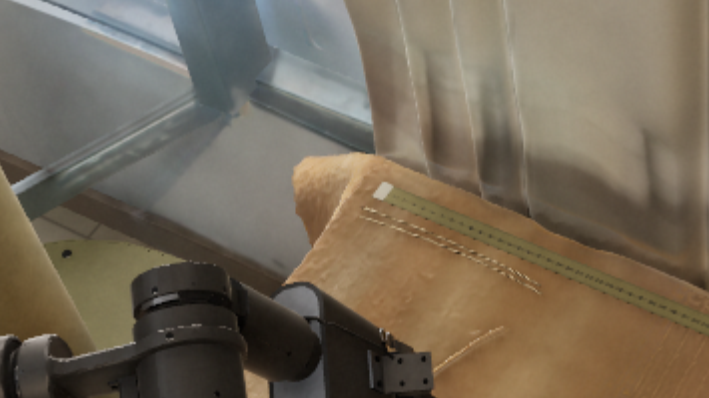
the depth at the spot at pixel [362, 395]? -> approximately 1.08 m
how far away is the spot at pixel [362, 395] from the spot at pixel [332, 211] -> approximately 0.50 m
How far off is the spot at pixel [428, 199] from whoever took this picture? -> approximately 1.48 m
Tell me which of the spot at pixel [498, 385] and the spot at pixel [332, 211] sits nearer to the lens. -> the spot at pixel [498, 385]
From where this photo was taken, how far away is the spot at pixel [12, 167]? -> approximately 2.51 m
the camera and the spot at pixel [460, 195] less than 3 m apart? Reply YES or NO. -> YES
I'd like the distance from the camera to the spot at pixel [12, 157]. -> approximately 2.51 m
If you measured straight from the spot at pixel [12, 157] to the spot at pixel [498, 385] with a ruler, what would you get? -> approximately 1.35 m
